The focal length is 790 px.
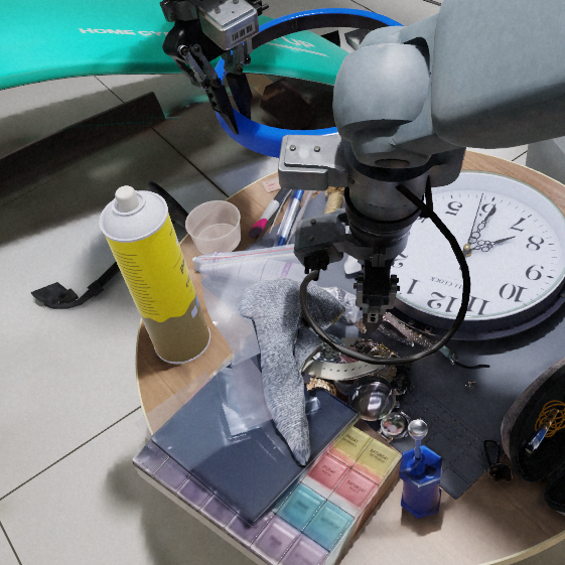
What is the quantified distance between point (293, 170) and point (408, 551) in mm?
356

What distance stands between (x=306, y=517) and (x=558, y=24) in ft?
1.543

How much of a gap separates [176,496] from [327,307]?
0.246 m

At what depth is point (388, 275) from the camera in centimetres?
71.9

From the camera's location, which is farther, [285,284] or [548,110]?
[285,284]

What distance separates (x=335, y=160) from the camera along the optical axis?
639 mm

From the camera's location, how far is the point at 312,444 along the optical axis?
752 millimetres

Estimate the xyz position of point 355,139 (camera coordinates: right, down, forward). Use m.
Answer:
(0.054, -0.105, 0.584)

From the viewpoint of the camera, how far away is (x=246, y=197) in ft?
3.417

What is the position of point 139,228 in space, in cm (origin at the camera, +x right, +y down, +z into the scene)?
(-13.2, -5.0, 72.8)

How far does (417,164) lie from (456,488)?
323 mm

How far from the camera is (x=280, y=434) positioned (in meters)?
0.764

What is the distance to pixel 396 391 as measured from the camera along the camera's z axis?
0.772 m

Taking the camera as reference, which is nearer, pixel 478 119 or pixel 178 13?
pixel 478 119

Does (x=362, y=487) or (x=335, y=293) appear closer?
(x=362, y=487)

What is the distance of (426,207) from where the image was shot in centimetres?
61.4

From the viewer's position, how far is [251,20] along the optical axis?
721 millimetres

